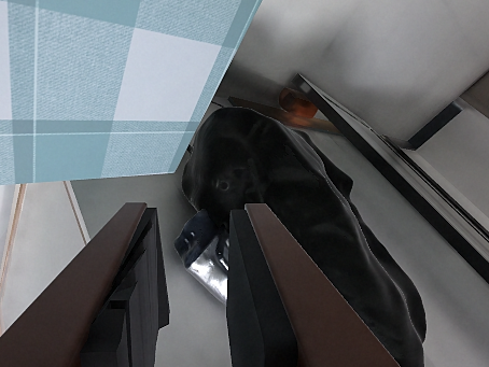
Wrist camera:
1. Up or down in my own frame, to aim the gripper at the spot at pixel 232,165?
down
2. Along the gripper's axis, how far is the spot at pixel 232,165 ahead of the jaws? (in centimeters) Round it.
about 33 centimeters
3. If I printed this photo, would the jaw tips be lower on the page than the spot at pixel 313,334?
no
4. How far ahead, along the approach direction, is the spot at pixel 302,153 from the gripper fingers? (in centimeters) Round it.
about 37 centimeters
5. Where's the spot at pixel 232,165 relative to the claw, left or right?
right
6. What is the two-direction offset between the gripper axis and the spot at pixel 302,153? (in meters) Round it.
0.14 meters right, 0.05 meters down
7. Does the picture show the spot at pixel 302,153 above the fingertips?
yes
